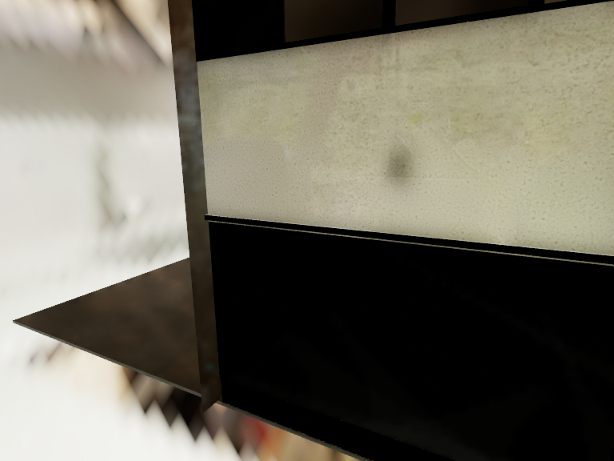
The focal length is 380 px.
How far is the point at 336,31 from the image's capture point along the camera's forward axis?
3.830 feet

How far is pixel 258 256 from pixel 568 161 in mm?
1030

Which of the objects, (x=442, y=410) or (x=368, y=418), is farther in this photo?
(x=368, y=418)

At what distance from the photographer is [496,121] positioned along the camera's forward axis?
3.317 ft

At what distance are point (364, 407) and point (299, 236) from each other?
669 millimetres

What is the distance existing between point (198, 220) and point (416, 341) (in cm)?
94.1

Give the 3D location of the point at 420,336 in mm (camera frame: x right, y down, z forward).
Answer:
(366, 343, 1235)

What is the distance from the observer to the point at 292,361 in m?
1.511

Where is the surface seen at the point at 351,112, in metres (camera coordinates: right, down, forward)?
(0.139, -0.368, 1.192)

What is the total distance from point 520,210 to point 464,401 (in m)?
0.624

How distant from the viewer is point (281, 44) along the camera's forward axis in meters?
1.257

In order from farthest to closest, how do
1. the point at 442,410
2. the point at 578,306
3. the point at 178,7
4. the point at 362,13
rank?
the point at 178,7 > the point at 442,410 > the point at 362,13 > the point at 578,306

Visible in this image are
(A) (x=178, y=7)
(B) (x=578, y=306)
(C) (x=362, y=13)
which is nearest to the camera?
(B) (x=578, y=306)

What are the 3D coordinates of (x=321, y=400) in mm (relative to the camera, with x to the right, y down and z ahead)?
(57, 659, 1481)

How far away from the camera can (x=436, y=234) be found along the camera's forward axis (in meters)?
1.144

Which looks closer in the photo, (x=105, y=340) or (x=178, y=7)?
(x=178, y=7)

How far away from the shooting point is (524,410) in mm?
1127

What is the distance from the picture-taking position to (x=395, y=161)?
3.800ft

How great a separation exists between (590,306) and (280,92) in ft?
3.624

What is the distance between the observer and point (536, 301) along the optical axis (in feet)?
3.454

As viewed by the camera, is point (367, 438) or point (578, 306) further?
point (367, 438)

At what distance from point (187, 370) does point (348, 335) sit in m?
1.068

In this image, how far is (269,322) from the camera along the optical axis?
5.009ft
